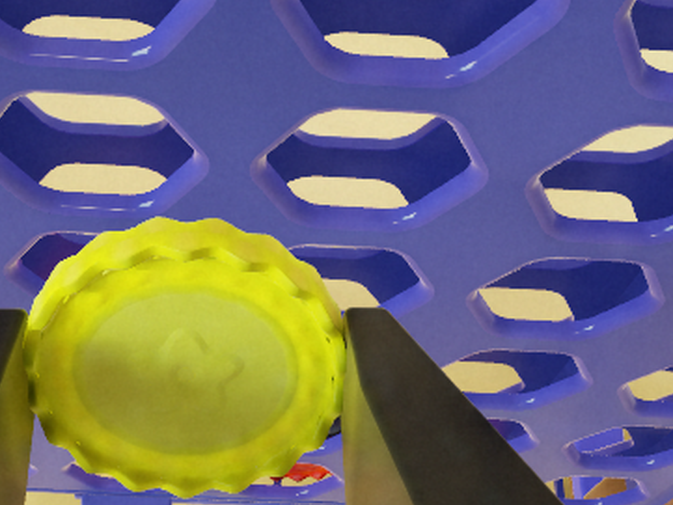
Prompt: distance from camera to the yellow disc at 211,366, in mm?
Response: About 105 millimetres

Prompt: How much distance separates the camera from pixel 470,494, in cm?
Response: About 8.0 centimetres

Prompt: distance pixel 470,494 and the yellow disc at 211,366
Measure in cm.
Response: About 3.4 centimetres

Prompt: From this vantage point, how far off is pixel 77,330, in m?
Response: About 0.102 metres

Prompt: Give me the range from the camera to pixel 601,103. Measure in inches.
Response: About 5.0 inches

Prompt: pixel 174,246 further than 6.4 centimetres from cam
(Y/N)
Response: Y

